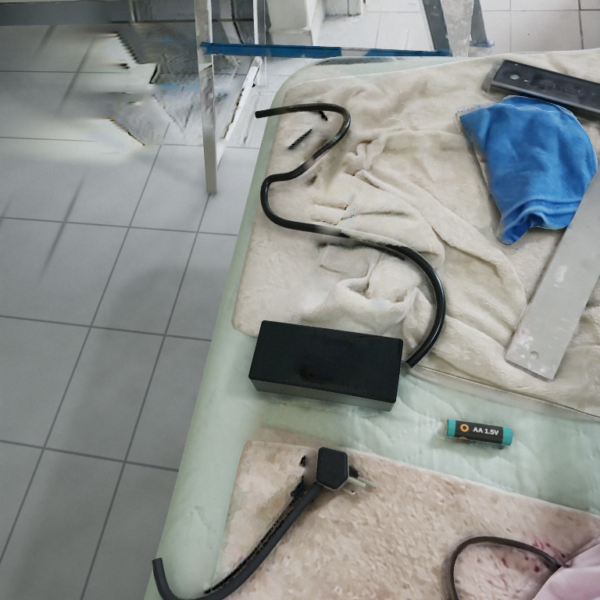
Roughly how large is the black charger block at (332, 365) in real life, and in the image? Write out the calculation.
Real size ≈ 12.0 cm
Edges: (253, 354), (399, 375)
Size in pixels = √((399 - 253)² + (375 - 354)²) = 148 px
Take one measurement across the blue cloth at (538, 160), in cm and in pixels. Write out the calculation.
Real size ≈ 10.4 cm
Edges: (484, 178), (592, 144)
Size in pixels = √((592 - 484)² + (178 - 144)²) = 113 px
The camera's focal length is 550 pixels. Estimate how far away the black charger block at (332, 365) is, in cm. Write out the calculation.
Depth = focal length · real size / size in pixels = 550 · 12.0 / 148 = 44.6 cm
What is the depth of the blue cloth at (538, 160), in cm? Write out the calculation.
Depth = focal length · real size / size in pixels = 550 · 10.4 / 113 = 50.6 cm
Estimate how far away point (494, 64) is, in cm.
62.4
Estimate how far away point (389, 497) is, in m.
0.417
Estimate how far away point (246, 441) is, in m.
0.459
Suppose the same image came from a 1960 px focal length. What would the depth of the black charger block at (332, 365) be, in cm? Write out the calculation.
Depth = focal length · real size / size in pixels = 1960 · 12.0 / 148 = 158.9 cm
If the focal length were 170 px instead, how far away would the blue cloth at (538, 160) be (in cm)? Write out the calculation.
Depth = focal length · real size / size in pixels = 170 · 10.4 / 113 = 15.6 cm
